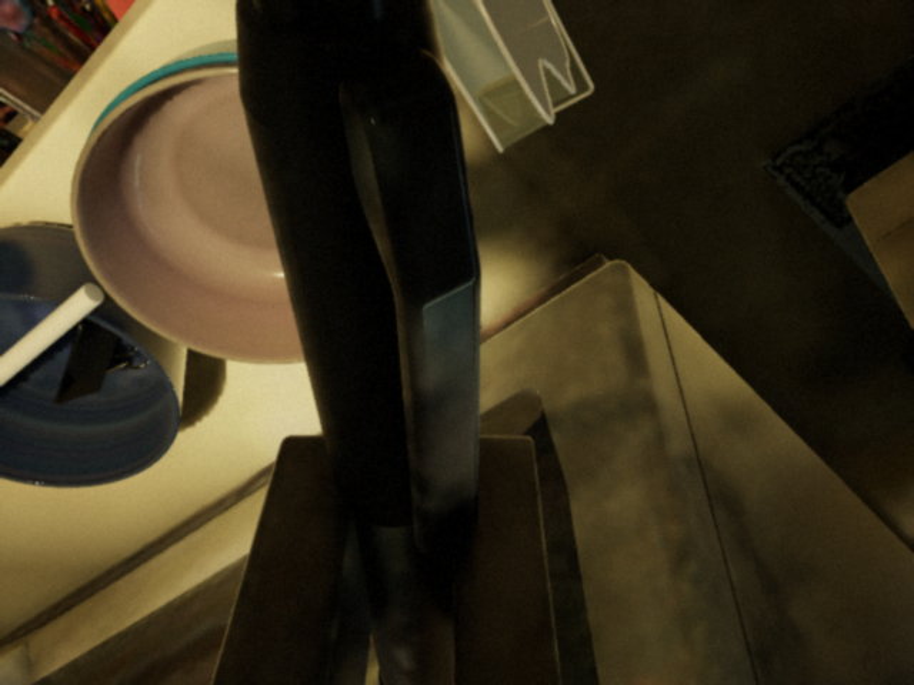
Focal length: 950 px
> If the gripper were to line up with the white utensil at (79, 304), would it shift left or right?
left
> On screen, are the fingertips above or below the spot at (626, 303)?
below
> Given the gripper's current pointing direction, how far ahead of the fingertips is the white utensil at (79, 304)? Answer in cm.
21.1
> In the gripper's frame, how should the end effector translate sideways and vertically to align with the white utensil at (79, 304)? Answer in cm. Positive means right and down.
(-12.1, 9.3)
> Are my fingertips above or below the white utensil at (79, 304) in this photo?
below
